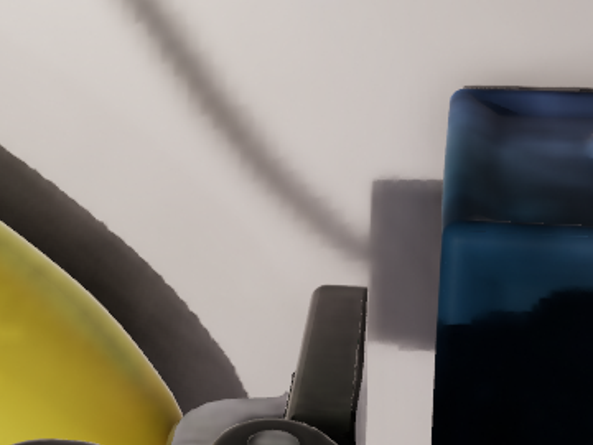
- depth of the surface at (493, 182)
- about 0.153 meters
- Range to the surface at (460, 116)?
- about 0.171 meters
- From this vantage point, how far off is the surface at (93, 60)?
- about 0.190 meters
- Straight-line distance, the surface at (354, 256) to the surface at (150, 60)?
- about 0.044 meters
